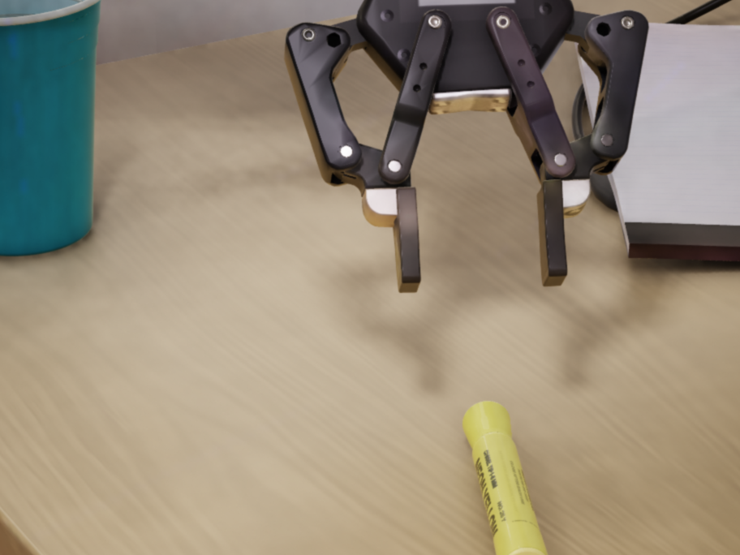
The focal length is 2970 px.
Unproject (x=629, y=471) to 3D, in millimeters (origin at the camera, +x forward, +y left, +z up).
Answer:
(1126, -98, -74)

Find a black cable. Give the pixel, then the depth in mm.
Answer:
(720, 2), 1569 mm

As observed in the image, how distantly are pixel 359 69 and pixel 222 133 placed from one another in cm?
11.0

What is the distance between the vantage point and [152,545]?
1.082m

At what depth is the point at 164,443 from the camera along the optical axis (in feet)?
3.793

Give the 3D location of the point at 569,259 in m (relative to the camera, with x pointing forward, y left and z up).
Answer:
(1.309, -0.088, 0.008)

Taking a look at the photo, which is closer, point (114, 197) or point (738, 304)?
point (738, 304)

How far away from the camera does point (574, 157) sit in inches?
44.21

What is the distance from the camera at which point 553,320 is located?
1.251m

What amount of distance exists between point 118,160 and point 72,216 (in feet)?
0.349

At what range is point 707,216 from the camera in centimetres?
131.1

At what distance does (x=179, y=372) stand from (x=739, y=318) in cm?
23.7

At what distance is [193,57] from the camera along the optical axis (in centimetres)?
155.7

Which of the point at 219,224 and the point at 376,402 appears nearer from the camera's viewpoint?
the point at 376,402

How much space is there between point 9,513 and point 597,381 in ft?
0.813

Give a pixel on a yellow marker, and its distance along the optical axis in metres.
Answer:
[504,481], 1.084 metres

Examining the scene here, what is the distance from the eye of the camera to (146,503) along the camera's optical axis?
1.112 meters

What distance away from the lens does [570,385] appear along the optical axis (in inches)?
47.04

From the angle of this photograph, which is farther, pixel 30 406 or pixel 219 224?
pixel 219 224
